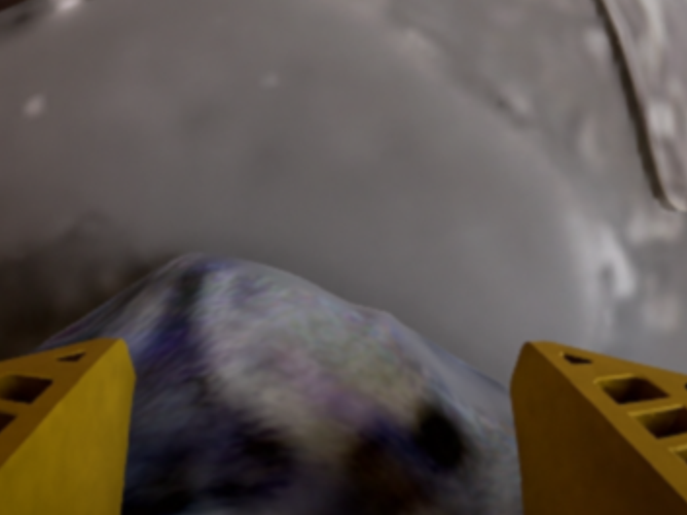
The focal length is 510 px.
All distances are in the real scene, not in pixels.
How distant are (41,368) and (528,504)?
9.2cm

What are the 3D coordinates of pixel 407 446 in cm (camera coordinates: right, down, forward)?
(1.4, 4.0, 10.3)

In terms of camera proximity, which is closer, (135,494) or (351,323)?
(135,494)

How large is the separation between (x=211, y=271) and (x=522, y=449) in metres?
0.083

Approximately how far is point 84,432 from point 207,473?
30mm

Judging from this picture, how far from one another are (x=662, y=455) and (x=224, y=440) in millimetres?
79

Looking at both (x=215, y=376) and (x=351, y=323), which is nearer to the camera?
(x=215, y=376)

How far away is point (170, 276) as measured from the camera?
12.3cm

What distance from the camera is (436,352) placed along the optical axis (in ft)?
0.456

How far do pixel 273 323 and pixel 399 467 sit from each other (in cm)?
4.2

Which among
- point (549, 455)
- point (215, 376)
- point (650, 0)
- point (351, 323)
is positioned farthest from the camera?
point (650, 0)

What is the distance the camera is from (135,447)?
91 millimetres

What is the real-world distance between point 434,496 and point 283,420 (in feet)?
0.118

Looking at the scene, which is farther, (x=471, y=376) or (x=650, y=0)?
(x=650, y=0)

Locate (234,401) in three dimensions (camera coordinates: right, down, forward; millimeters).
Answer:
(-22, 30, 101)

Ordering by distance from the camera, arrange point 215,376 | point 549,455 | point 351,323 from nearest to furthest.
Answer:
1. point 549,455
2. point 215,376
3. point 351,323

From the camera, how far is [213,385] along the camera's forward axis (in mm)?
100

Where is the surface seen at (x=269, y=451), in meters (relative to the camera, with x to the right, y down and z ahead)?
(-0.014, 0.039, 0.097)

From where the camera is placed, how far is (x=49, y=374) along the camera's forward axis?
7.1 cm

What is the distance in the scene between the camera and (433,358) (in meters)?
0.130

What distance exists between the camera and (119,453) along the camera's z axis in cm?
8.6

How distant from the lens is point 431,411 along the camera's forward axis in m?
0.111

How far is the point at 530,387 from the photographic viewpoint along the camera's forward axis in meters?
0.093
